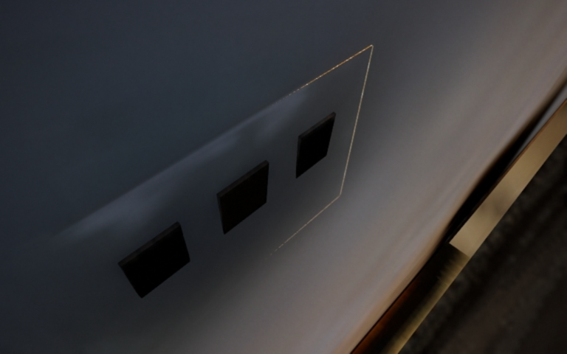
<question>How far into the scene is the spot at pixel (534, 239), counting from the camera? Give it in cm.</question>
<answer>19.5 centimetres</answer>
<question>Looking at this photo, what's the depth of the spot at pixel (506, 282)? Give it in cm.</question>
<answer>17.4 centimetres</answer>
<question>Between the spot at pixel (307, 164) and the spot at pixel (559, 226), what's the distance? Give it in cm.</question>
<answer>11.1 centimetres</answer>
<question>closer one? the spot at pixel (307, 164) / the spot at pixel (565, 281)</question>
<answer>the spot at pixel (565, 281)</answer>
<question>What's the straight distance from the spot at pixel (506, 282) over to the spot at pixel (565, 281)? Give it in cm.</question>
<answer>9.3 centimetres</answer>
